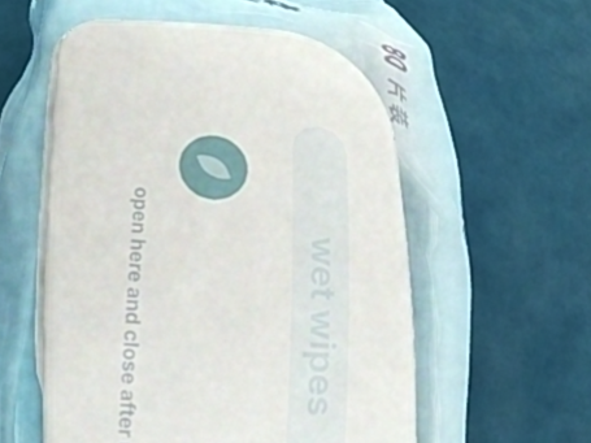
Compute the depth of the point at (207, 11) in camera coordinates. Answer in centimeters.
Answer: Close to 12.1 centimeters.
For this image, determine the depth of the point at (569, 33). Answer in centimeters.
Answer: 22.8 centimeters or so.
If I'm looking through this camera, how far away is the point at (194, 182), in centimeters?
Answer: Depth: 10.2 centimeters.
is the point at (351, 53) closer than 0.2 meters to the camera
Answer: yes
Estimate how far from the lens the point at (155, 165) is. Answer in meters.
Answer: Estimated at 0.100 meters.
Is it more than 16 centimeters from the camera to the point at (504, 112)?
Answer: yes
